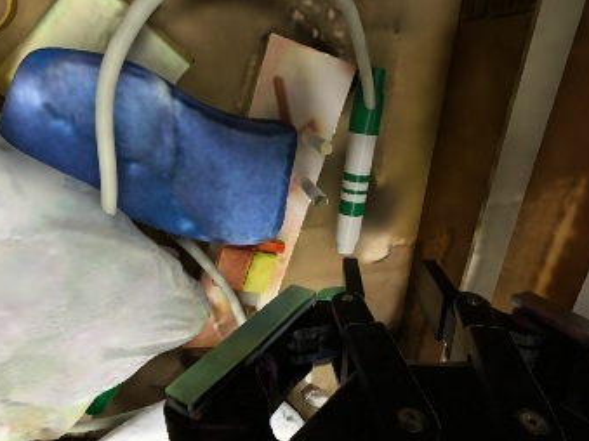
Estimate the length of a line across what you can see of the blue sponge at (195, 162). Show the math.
Physical size ≈ 6.5 cm
Edge pixels: (173, 232), (214, 107)
Size in the image = sqrt((214 - 173)^2 + (232 - 107)^2) = 132 px
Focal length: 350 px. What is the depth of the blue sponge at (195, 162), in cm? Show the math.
Distance = focal length * physical size / size in the image = 350 * 6.5 / 132 = 17.2 cm
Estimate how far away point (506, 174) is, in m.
0.172
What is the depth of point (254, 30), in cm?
18.7
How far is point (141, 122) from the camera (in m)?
0.151
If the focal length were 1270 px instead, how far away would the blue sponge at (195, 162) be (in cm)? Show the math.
Distance = focal length * physical size / size in the image = 1270 * 6.5 / 132 = 62.5 cm
